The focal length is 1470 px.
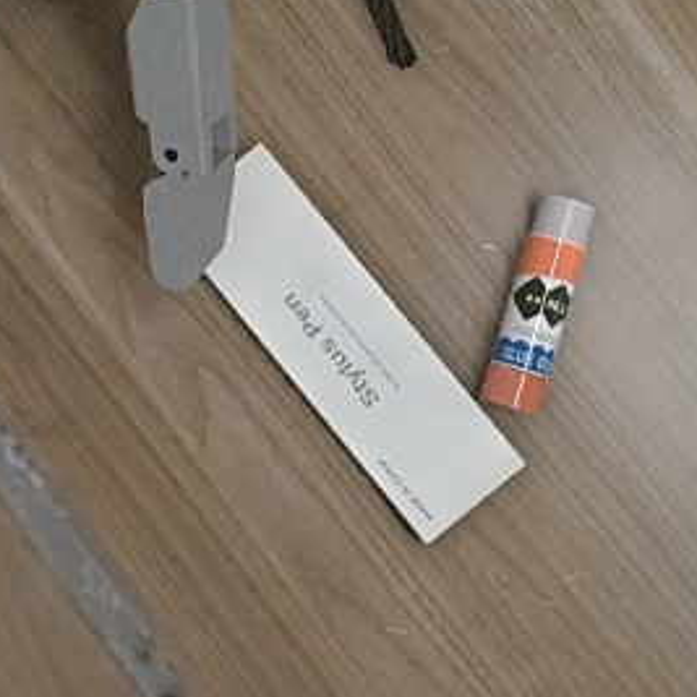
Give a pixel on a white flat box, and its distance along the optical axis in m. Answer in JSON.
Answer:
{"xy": [445, 473], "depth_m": 0.665}

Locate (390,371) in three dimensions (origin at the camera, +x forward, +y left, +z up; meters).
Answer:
(0.667, -0.019, -0.011)

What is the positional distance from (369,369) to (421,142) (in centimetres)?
10.9

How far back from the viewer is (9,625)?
68.9 centimetres

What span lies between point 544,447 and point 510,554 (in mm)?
52

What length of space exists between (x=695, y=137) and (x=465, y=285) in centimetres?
12.5

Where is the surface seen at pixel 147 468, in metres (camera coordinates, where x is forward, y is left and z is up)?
(0.688, 0.094, -0.056)

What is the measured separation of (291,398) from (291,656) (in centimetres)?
12.0

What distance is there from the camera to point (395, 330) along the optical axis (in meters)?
0.67

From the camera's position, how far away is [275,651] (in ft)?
2.24

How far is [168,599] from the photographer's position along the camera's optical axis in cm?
68.6

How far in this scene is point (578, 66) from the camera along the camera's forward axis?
2.236ft

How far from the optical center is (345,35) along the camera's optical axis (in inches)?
27.03

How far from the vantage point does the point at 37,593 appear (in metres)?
0.69

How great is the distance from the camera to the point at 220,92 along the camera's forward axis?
565mm
